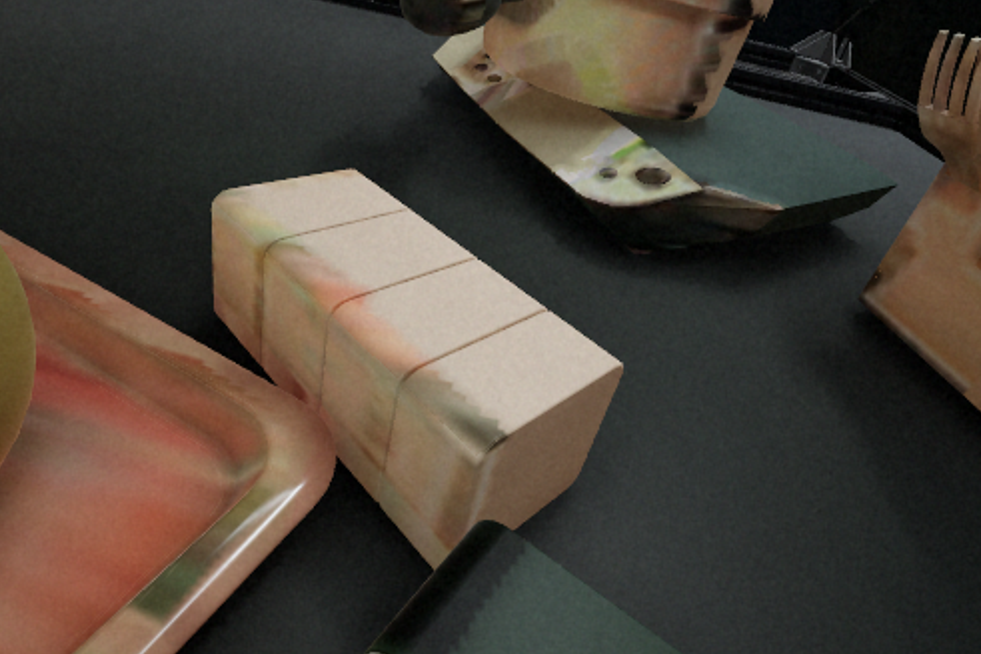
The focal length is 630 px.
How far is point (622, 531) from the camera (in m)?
0.131
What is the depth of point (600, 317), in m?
0.198
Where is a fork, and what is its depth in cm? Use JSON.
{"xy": [956, 129], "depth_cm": 18.3}
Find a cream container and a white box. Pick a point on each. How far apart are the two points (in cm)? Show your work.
Cream container: pixel (610, 5), depth ≈ 23.4 cm
White box: pixel (310, 273), depth ≈ 12.3 cm
Difference in the image plane ≈ 12.9 cm
Depth difference = 23.4 − 12.3 = 11.1 cm
Straight-line distance = √(difference in the image plane² + depth difference²) = √(12.9² + 11.1²) = 17.0 cm
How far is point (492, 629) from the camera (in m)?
0.071
